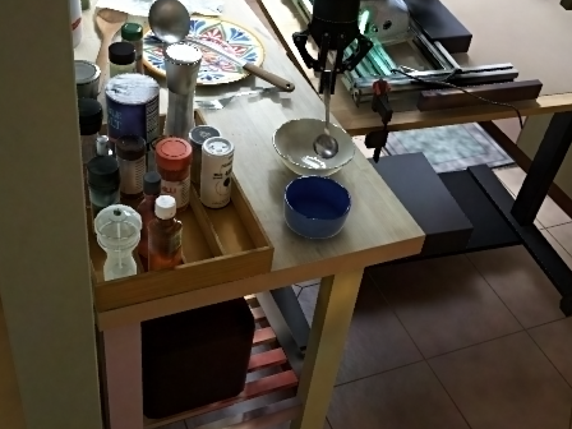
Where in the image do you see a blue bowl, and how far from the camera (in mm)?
[310,194], 1246 mm

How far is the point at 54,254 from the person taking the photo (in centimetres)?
88.9

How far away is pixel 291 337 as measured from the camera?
172.6 centimetres

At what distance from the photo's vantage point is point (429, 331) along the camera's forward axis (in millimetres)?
2287

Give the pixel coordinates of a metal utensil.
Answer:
[331,146]

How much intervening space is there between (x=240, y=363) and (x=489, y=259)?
130.8cm

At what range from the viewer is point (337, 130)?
4.358 ft

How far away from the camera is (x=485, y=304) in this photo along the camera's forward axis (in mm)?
2396

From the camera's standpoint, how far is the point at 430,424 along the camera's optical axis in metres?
2.048

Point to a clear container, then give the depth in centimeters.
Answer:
[118,227], 96.8 centimeters

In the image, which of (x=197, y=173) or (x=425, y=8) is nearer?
(x=197, y=173)

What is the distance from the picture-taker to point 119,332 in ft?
3.893

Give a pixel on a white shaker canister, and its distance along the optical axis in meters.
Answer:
(210, 184), 1.162 meters

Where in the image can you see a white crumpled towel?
(124, 1)

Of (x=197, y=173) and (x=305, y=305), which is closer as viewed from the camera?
(x=197, y=173)

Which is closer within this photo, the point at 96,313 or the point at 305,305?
the point at 96,313

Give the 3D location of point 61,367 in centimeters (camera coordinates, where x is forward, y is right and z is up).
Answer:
(103.8, -31.3, -21.3)

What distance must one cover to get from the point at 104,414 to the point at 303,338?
2.262 ft

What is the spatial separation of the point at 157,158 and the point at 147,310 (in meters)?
0.226

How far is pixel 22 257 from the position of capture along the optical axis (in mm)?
871

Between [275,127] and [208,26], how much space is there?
0.362 meters

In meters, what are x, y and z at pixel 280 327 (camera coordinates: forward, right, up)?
(1.744, -0.014, -0.263)
